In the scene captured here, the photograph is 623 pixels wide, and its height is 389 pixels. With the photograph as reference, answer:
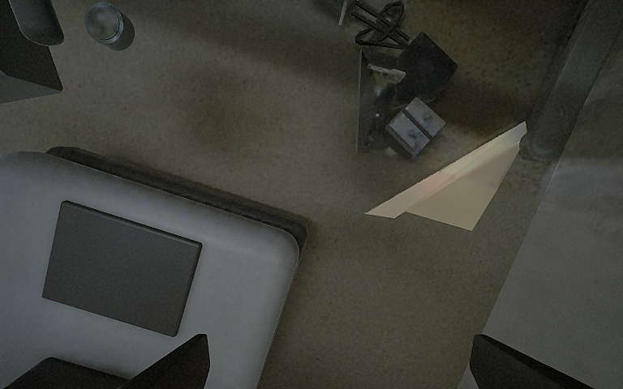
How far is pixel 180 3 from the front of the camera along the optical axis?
485mm

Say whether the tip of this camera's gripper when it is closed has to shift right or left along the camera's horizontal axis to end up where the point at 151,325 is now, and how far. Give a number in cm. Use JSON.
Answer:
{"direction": "left", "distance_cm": 24.1}

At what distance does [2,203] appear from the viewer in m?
0.336

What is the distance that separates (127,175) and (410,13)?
2.025 feet

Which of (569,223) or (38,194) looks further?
(569,223)

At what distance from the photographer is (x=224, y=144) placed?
1.699 feet

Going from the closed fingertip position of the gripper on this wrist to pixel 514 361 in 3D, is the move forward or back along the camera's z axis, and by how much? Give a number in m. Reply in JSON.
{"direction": "back", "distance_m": 0.018}

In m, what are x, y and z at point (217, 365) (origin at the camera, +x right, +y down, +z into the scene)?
(-0.141, 0.258, 0.364)

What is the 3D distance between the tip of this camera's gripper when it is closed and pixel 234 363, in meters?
0.367

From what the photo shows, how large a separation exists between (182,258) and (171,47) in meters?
0.436

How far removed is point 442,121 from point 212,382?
599 mm

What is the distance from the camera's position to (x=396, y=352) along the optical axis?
57.4 cm

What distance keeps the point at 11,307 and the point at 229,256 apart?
1.090 feet

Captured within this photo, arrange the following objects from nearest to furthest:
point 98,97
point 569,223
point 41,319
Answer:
point 41,319 → point 569,223 → point 98,97

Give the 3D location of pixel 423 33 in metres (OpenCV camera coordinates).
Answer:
(0.210, -0.304, 0.455)

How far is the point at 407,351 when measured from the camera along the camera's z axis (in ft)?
1.880

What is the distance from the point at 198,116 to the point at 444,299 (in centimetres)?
68.2

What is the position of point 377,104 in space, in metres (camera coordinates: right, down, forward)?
(0.132, -0.180, 0.481)

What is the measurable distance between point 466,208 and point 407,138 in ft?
0.698

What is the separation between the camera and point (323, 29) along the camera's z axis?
0.489m

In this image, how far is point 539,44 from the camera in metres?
0.490

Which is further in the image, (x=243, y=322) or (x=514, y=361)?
(x=243, y=322)

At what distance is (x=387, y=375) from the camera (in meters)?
0.581

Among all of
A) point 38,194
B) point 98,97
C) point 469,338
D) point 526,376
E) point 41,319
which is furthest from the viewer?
point 469,338

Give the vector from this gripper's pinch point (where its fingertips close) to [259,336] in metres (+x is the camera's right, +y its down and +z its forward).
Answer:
(-0.087, 0.161, 0.281)

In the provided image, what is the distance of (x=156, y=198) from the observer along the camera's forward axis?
35.8 cm
